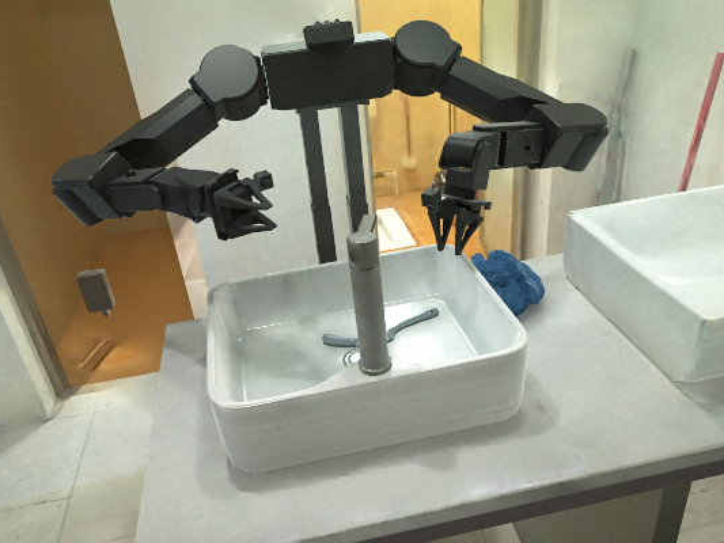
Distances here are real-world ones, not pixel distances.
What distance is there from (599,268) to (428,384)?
1.543 feet

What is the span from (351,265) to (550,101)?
2.242 feet

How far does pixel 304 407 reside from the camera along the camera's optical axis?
850 mm

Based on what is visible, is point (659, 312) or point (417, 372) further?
point (659, 312)

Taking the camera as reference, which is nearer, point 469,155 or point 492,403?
point 492,403

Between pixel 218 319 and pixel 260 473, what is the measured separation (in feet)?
0.97

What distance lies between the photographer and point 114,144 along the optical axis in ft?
3.95

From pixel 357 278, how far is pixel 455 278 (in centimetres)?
42.2

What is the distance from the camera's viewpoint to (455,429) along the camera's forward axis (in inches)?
36.84

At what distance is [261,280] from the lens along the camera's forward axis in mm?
1146

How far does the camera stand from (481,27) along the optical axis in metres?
2.59

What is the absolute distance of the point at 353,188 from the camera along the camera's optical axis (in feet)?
4.92

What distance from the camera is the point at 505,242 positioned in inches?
103.20

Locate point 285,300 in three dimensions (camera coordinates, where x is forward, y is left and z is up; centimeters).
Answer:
(117.2, 14.7, -5.6)

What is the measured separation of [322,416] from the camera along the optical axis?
2.834ft

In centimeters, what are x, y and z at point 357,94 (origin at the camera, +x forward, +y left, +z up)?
(126.5, 0.9, 36.8)

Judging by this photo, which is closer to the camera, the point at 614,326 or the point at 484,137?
the point at 484,137
